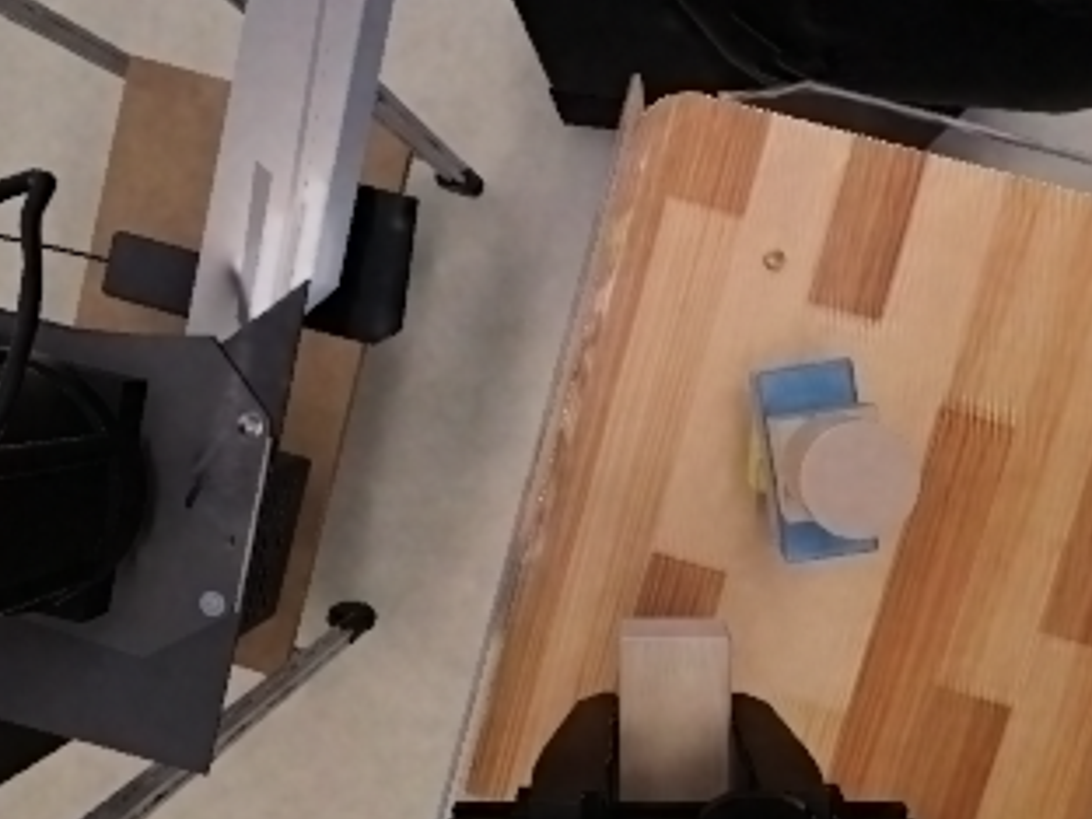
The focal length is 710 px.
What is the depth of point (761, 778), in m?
0.152
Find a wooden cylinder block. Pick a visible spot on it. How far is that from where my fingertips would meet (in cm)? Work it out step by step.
Where the fingertips would meet: pixel (673, 730), depth ≈ 19.4 cm
Wooden cylinder block: pixel (869, 491), depth ≈ 17.2 cm
Ahead = object depth − fingertip depth = 17.2 − 19.4 = -2.2 cm
Right of the fingertips ≈ 4.7 cm
Down from the fingertips ≈ -6.7 cm
Straight-line distance = √(ahead² + right² + down²) = √((-2.2)² + 4.7² + (-6.7)²) = 8.5 cm
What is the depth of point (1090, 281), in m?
0.266
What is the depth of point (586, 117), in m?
0.776
